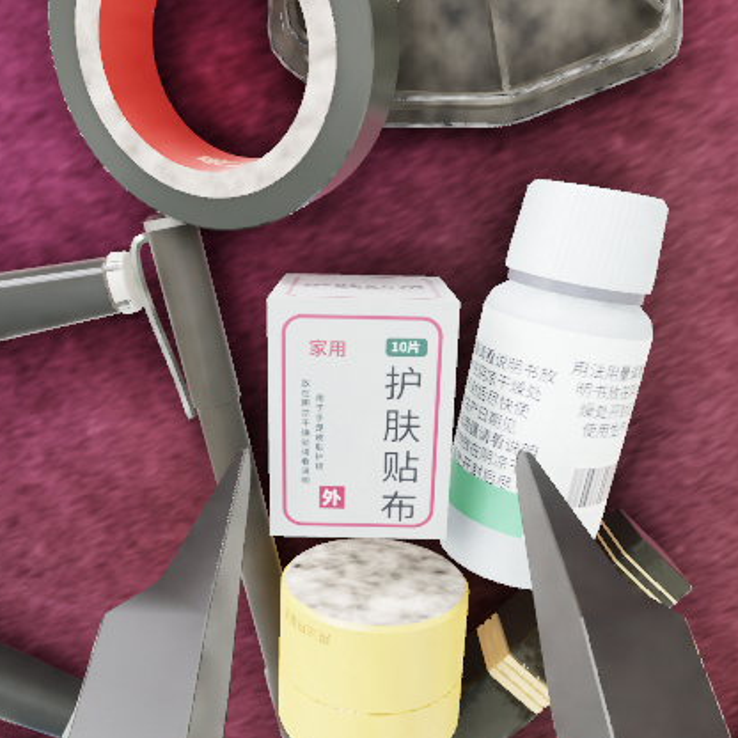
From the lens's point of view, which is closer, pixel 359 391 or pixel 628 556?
pixel 359 391

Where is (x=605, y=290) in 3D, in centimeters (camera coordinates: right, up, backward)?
(4.3, 1.4, -13.2)

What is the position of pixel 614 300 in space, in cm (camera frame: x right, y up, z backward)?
(4.5, 1.2, -13.3)

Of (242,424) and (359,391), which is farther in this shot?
(242,424)

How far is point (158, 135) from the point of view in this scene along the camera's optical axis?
0.453 ft

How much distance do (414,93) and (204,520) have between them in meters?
0.090

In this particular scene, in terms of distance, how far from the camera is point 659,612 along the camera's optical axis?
0.084 metres

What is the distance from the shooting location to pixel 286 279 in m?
0.150

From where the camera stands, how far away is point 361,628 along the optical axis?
0.138 metres

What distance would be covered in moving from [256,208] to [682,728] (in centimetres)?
10.3

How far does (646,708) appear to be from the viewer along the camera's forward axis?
75 mm

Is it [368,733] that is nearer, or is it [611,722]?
[611,722]

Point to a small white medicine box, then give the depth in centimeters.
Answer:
[345,437], 13.3 centimeters

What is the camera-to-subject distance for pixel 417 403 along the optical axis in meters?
0.131

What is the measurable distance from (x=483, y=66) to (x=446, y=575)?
0.105 m

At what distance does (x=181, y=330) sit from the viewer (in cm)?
15.3

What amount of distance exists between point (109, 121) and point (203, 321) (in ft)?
0.139

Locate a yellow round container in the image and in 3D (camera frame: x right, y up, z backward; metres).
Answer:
(375, 634), at (0.001, -0.051, -0.137)

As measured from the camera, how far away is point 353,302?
127 mm
